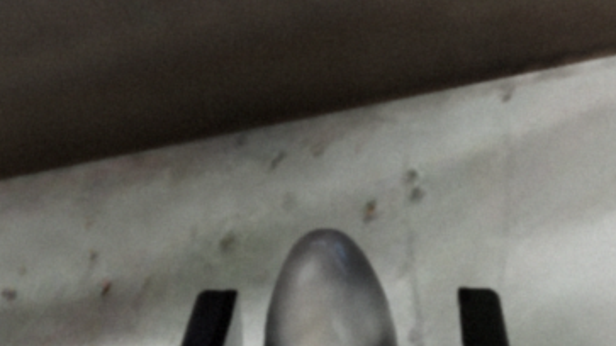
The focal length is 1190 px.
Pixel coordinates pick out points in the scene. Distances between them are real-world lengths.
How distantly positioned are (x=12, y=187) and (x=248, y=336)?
0.097 meters

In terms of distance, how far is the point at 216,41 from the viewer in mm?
264

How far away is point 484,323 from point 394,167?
96 millimetres

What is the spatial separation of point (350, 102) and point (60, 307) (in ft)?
0.287

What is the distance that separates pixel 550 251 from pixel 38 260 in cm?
13.7

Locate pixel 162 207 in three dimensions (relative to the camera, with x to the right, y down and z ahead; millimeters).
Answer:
(-36, 9, 295)

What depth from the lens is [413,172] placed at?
10.38 inches

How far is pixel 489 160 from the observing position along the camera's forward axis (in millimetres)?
255

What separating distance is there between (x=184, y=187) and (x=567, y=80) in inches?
3.88

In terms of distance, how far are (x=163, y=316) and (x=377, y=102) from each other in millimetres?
70

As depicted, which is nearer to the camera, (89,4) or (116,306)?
(89,4)

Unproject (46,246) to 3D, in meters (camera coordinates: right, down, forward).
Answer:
(-0.066, 0.019, 0.308)

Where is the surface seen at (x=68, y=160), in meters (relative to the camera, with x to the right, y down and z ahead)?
(-0.063, -0.003, 0.316)

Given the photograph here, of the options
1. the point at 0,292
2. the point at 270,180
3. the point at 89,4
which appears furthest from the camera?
the point at 0,292

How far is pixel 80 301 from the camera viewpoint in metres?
0.293

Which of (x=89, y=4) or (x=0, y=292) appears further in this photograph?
(x=0, y=292)

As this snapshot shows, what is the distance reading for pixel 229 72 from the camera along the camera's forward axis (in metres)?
0.273

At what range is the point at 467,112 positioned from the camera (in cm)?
26.5

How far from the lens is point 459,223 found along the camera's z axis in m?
0.251

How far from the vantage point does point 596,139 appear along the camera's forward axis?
0.245 metres

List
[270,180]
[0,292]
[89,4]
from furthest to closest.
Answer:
1. [0,292]
2. [270,180]
3. [89,4]

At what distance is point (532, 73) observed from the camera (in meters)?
0.261
